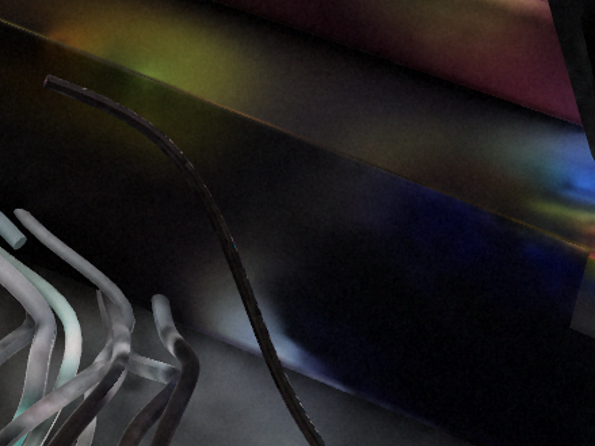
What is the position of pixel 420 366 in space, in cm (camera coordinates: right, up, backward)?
(3.6, -4.2, -106.4)

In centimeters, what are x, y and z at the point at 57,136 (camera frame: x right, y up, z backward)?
(-7.2, 2.6, -107.4)

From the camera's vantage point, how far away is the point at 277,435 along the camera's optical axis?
1072mm

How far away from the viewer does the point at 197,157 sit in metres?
1.053

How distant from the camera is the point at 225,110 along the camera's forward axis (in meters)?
1.036

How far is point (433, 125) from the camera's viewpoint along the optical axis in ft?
3.407

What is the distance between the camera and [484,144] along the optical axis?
1.034m

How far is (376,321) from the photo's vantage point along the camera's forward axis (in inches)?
41.76

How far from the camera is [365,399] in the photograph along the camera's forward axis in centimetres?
108.3

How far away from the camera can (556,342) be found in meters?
1.033

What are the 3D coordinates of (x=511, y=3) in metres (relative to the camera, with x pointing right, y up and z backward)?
(0.061, 0.062, -1.021)

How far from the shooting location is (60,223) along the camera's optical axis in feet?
3.598
